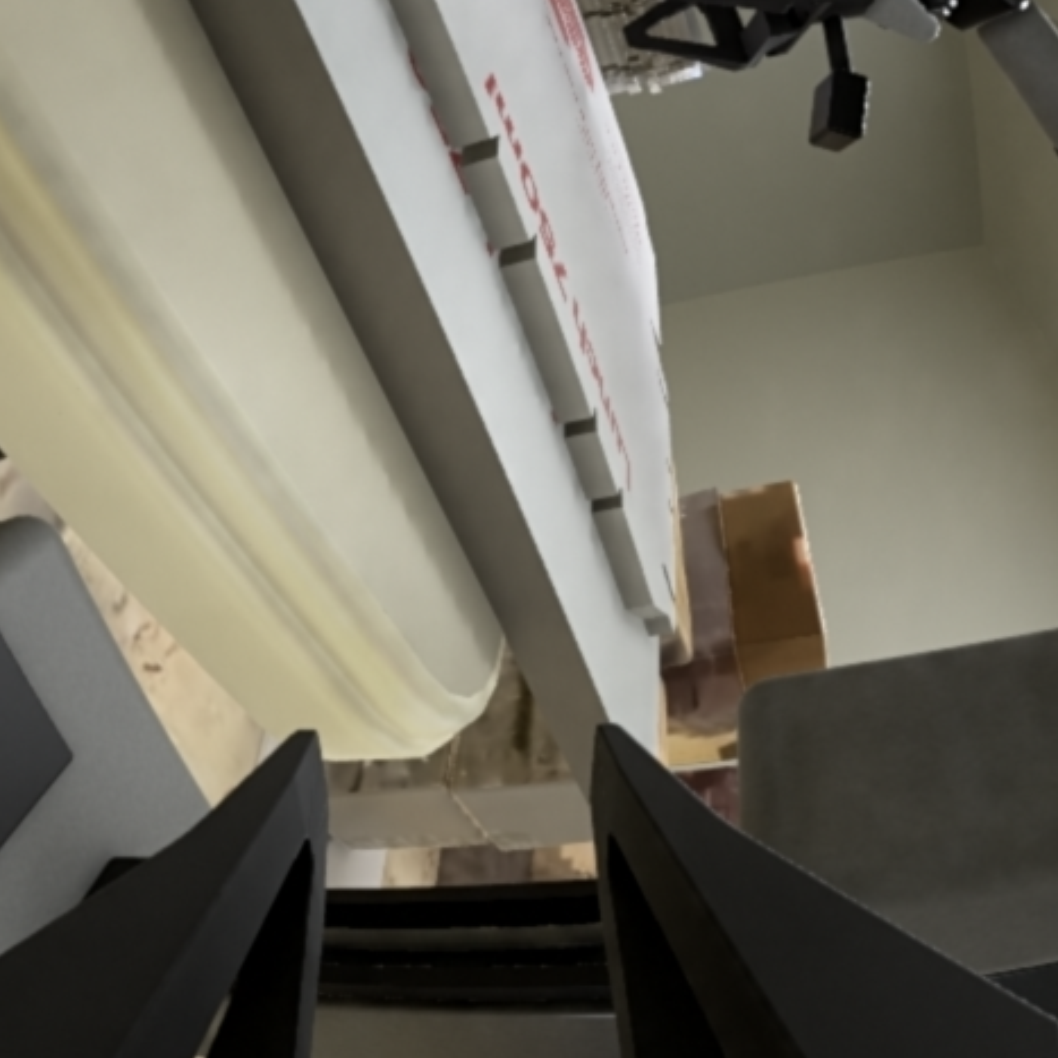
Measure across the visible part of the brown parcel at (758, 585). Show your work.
True span ≈ 17.1 cm
Opposite edges: (729, 592), (813, 575)
Span in the image = √((813 − 729)² + (592 − 575)²) = 86 px
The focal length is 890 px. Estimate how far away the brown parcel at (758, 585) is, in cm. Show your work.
Depth = focal length × true span ÷ span in the image = 890 × 17.1 ÷ 86 = 177.0 cm
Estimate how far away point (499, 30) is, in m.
0.233
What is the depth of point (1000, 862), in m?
0.310
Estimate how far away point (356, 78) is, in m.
0.149
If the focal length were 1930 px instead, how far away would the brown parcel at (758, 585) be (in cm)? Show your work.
Depth = focal length × true span ÷ span in the image = 1930 × 17.1 ÷ 86 = 383.8 cm
